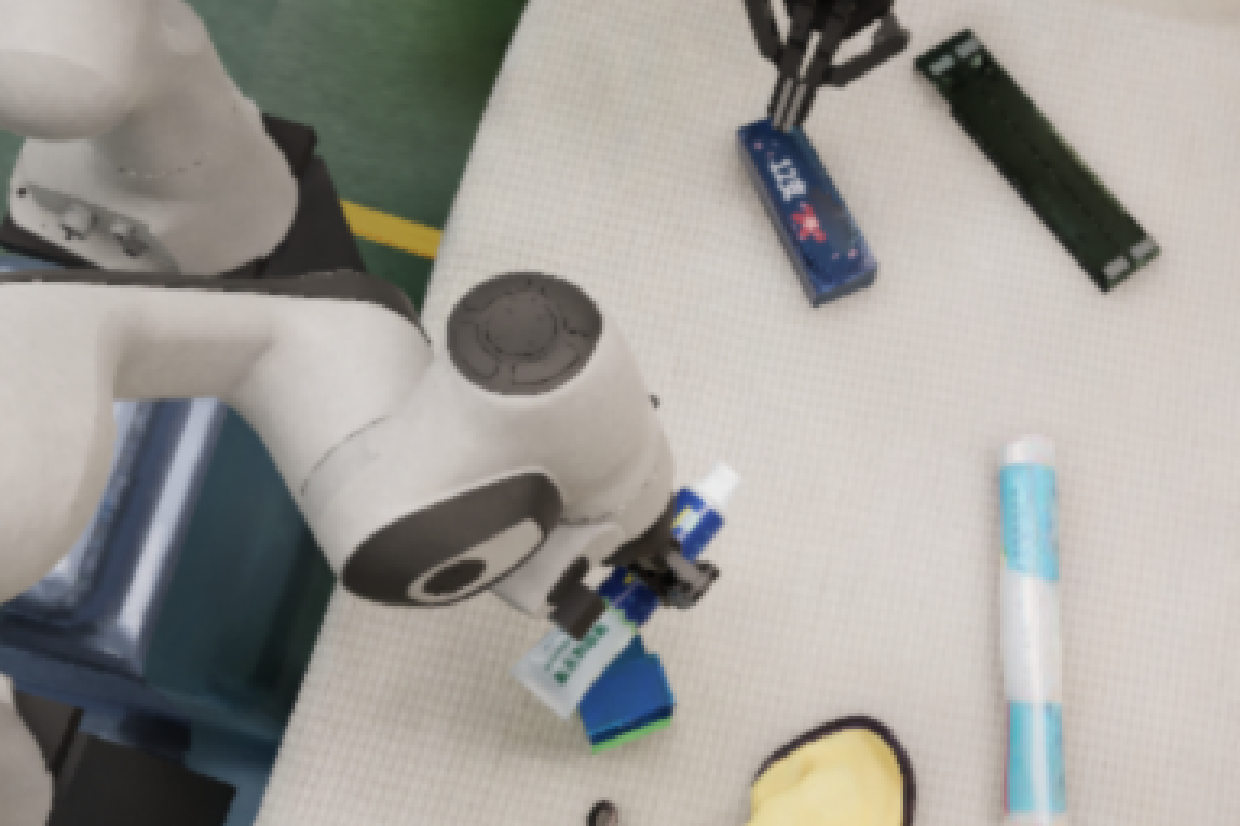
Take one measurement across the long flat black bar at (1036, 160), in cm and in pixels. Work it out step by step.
Actual size ≈ 26.8 cm
Edge pixels: (936, 46), (1132, 271)
Size in pixels = √((1132 − 936)² + (271 − 46)²) = 298 px
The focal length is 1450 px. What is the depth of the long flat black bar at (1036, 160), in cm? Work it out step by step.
Depth = focal length × actual size / size in pixels = 1450 × 26.8 / 298 = 130.4 cm
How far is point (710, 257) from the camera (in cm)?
122.9
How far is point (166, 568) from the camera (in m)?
1.16
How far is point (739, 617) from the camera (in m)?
1.14
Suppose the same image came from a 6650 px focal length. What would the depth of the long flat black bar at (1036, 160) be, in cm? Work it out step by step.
Depth = focal length × actual size / size in pixels = 6650 × 26.8 / 298 = 598.1 cm
